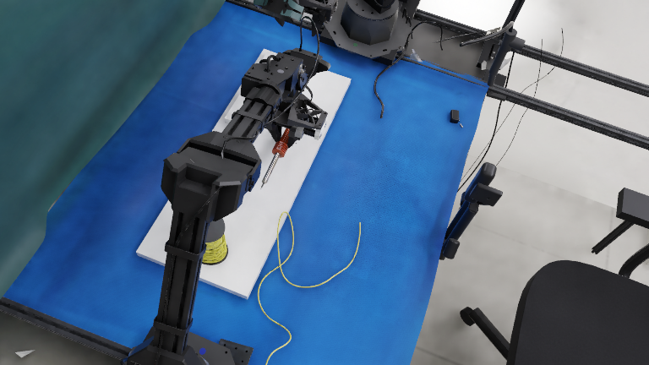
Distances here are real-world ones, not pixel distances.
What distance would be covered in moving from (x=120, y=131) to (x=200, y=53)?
27.6 centimetres

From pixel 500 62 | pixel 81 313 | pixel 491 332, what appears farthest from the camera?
pixel 491 332

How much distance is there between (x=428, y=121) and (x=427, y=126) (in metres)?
0.016

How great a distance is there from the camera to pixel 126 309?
95.7cm

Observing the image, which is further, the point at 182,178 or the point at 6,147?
the point at 6,147

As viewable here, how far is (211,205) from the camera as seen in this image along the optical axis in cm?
63.2

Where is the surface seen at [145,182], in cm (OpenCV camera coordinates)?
(-35.7, -0.1, 109.6)

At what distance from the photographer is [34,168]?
0.965m

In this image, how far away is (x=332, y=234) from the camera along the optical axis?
3.521ft

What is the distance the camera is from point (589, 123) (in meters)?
1.267

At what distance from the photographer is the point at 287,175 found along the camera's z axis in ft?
3.662

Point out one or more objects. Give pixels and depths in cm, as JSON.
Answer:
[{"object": "red soldering iron", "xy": [280, 151], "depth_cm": 107.2}]

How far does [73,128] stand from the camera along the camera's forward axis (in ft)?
3.389

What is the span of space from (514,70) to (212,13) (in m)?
0.938

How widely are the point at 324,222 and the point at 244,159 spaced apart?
1.350 ft

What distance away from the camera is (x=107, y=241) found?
102.2 centimetres

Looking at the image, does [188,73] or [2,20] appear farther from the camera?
[188,73]

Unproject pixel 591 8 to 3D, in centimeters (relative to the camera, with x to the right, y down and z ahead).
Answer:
(71.0, -46.1, 145.5)
